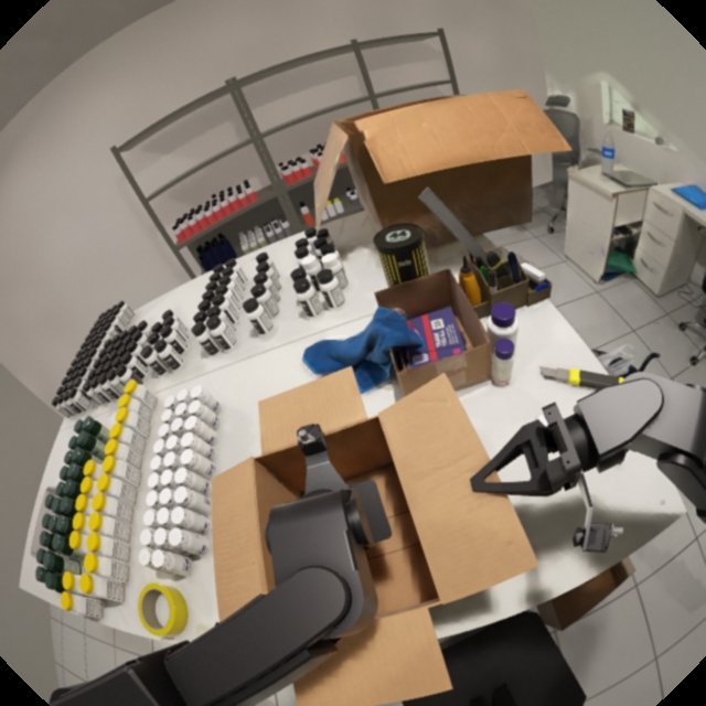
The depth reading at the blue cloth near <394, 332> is 55.6 cm.
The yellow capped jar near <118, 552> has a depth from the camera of 46.1 cm.
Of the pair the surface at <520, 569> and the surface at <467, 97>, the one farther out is the surface at <467, 97>.
